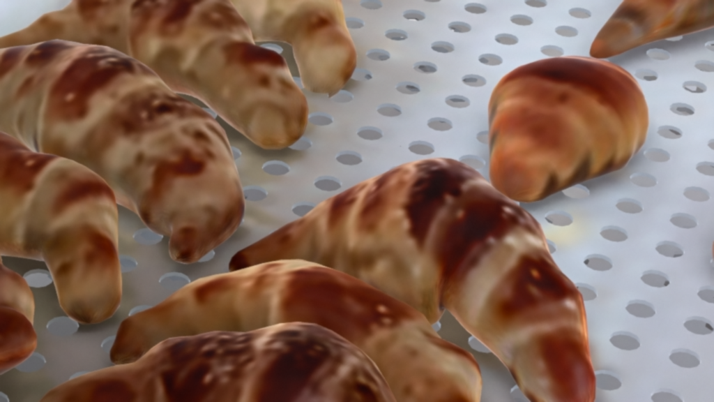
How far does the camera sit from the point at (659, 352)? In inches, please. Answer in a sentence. That's 18.7 inches.
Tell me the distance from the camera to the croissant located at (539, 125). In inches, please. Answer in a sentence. It's 20.8 inches away.
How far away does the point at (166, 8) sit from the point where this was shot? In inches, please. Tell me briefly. About 21.5 inches.
